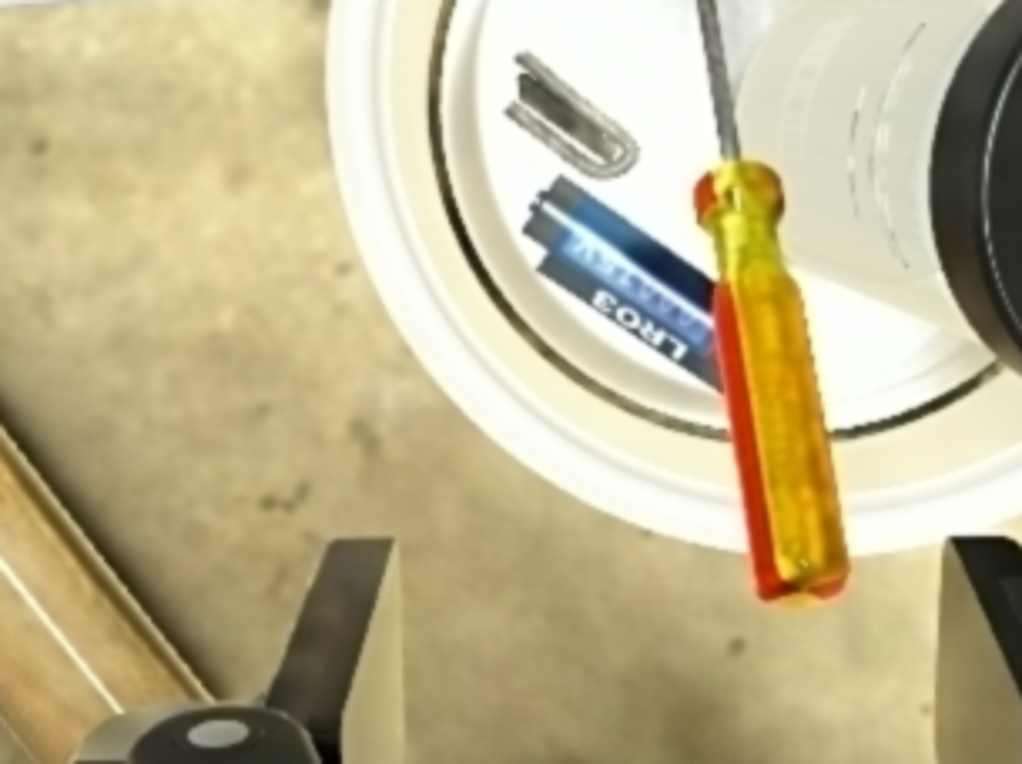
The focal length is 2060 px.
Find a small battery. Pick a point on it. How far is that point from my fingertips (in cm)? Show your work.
Where the fingertips would meet: pixel (670, 636), depth ≈ 18.1 cm
Small battery: pixel (638, 263), depth ≈ 29.7 cm
Ahead = object depth − fingertip depth = 29.7 − 18.1 = 11.6 cm
Right of the fingertips ≈ -0.1 cm
Down from the fingertips ≈ -4.7 cm
Straight-line distance = √(ahead² + right² + down²) = √(11.6² + (-0.1)² + (-4.7)²) = 12.5 cm
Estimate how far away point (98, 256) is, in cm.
31.0
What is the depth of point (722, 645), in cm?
32.2
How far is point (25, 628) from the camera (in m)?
0.297
